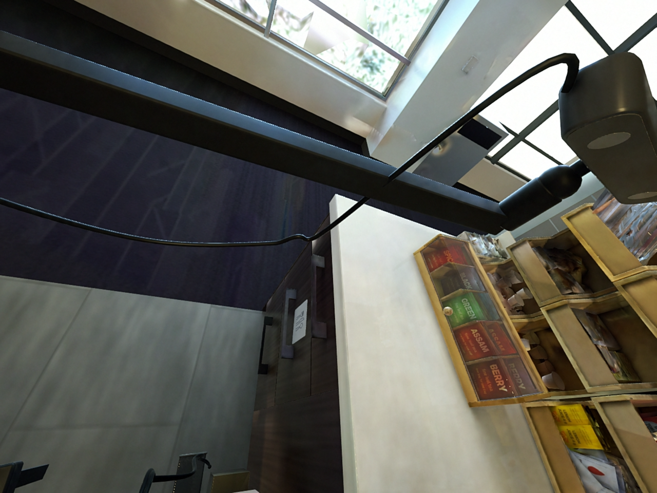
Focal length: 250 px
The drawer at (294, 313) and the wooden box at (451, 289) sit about 47.1 cm from each other.
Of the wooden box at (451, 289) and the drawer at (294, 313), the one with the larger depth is the drawer.
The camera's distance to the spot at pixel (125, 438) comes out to 83.6 cm.
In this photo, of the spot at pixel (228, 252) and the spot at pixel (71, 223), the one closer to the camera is the spot at pixel (71, 223).
